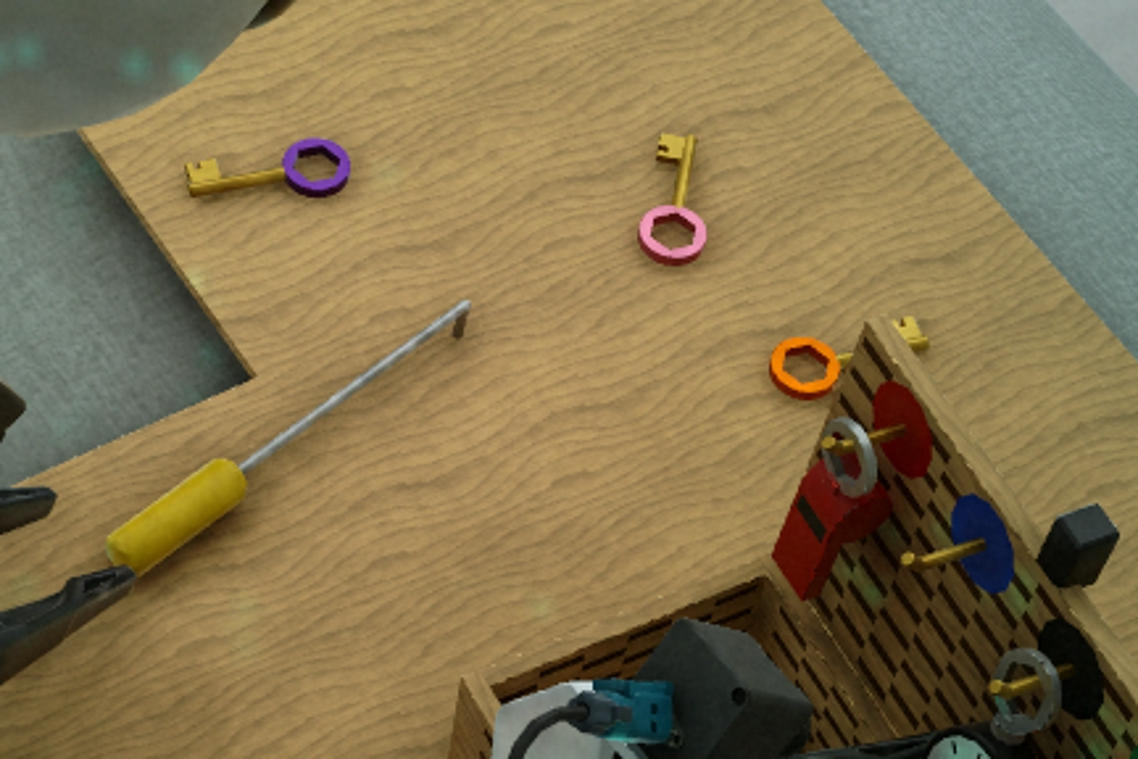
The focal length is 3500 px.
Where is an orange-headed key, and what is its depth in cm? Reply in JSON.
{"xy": [791, 386], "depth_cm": 109.3}
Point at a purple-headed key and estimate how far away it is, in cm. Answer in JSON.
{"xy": [198, 177], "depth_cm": 112.0}
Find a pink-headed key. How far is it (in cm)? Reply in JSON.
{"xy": [649, 246], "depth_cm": 112.1}
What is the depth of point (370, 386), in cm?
108.3
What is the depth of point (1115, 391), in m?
1.11
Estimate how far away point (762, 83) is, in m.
1.17
